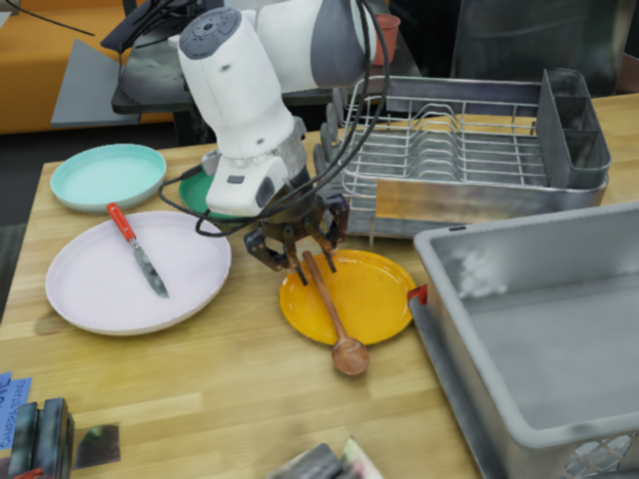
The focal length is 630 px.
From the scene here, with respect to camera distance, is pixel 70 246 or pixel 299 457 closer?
pixel 299 457

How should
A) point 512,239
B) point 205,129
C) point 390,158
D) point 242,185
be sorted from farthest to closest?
point 205,129, point 390,158, point 512,239, point 242,185

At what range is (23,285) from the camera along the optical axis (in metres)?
0.86

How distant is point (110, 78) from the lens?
1.48m

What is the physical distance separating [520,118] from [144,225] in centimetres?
72.2

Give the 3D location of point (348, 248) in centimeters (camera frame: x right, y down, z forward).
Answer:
(4.2, 1.4, 90.3)

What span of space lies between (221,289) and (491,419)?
1.282 ft

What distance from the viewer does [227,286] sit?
33.29 inches

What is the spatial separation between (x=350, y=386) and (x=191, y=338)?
20.7 cm

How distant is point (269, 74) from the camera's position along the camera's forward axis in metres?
0.63

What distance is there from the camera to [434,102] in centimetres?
108.7

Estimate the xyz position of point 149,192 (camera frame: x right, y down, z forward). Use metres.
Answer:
(-0.269, -0.075, 0.999)

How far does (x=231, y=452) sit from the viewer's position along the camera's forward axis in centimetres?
64.8

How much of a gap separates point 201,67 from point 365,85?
174 millimetres

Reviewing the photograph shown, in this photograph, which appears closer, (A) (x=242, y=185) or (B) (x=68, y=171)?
(A) (x=242, y=185)

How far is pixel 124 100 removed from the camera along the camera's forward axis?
3.894ft

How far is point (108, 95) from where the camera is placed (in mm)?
1409
